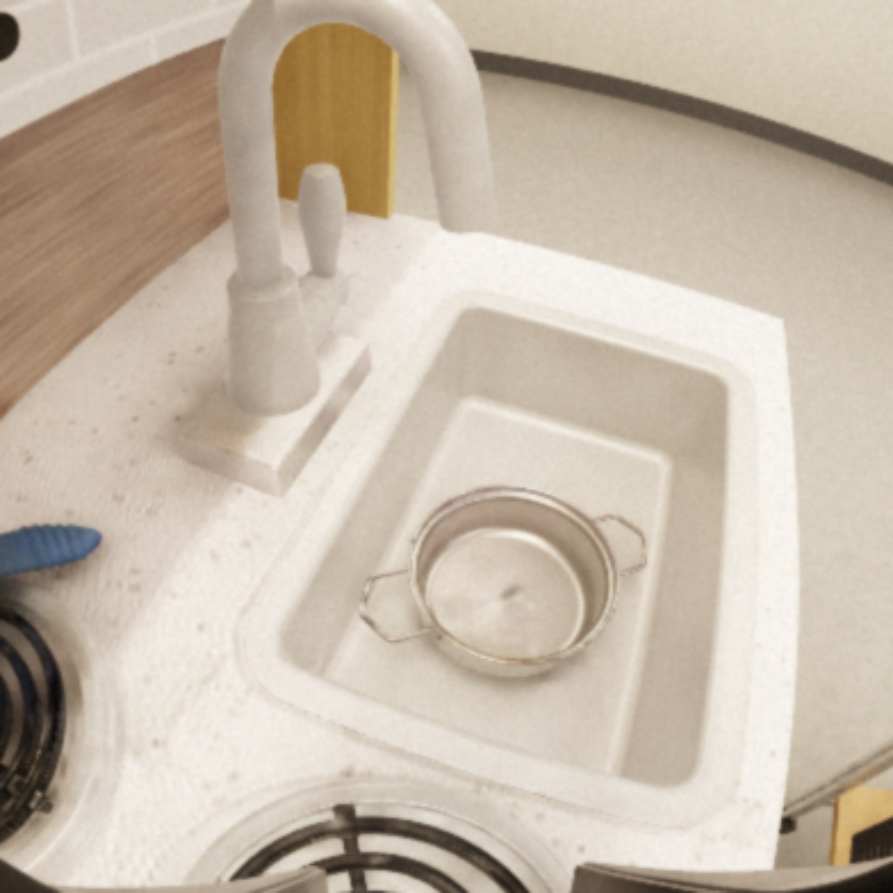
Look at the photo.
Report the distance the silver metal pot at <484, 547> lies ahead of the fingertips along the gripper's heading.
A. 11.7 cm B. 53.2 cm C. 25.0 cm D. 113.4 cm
C
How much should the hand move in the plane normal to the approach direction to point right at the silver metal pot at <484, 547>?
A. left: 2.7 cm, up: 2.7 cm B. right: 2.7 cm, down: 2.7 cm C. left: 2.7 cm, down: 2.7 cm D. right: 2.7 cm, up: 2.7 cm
B
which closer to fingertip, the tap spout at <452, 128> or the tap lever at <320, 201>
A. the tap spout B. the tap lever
A
